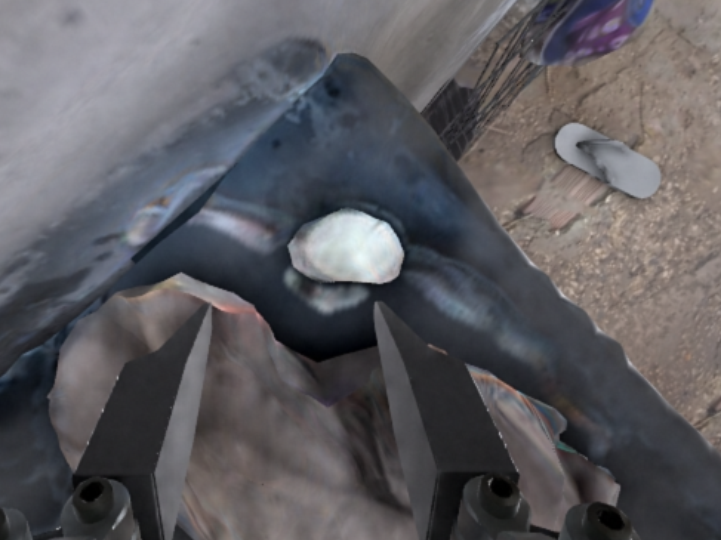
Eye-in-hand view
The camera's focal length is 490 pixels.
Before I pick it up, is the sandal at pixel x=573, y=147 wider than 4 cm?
Yes.

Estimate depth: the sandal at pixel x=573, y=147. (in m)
1.061 m.

